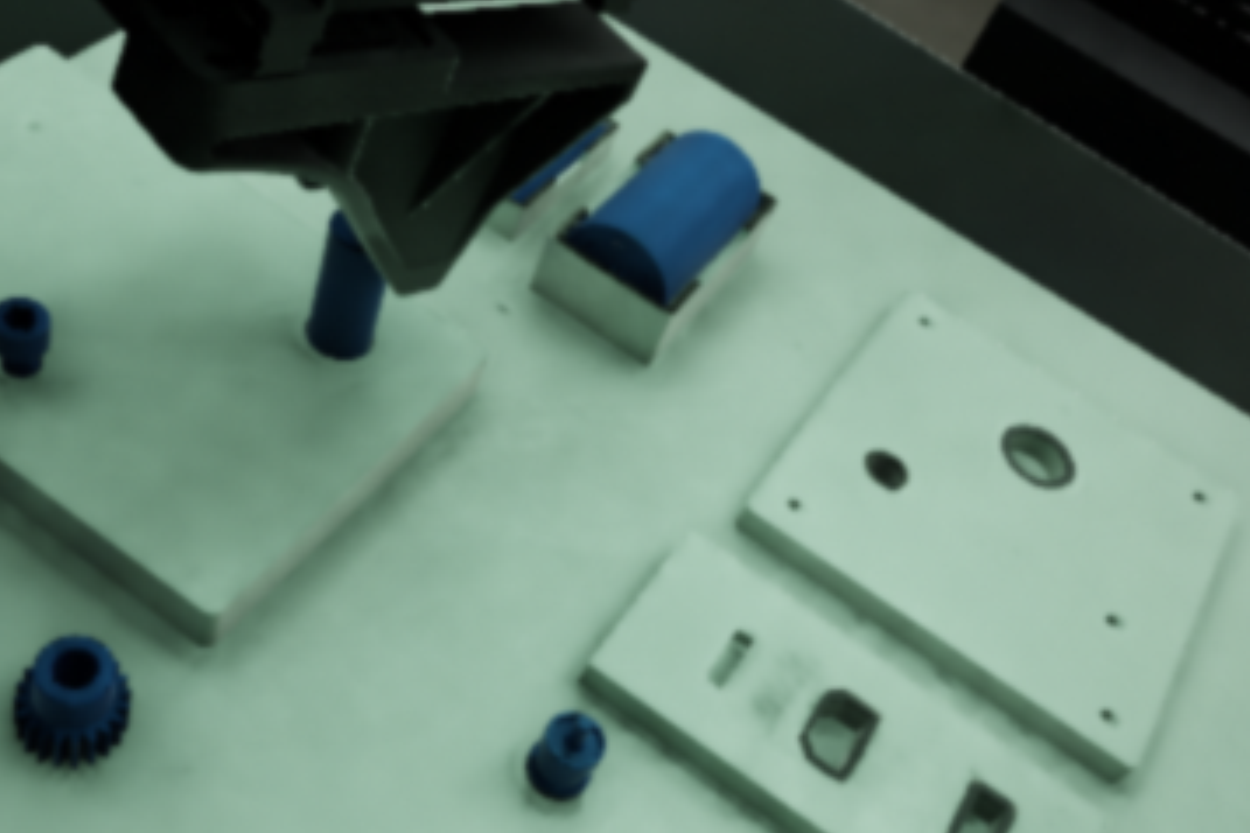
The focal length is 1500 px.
Prompt: Could you tell me whether the thick blue cylinder @ x=684, y=194 would fit into a gap 1.5 centimetres wide? Return a boolean.
Response: false

Prompt: need width of the small blue gear @ x=85, y=719
Response: about 2.1 centimetres

Prompt: How far away does the thick blue cylinder @ x=684, y=194 sit from the point where this was shot?
Response: about 40.4 centimetres

Prompt: From where this photo was taken, how far away is the small blue cylinder @ x=19, y=344?
Response: about 32.1 centimetres

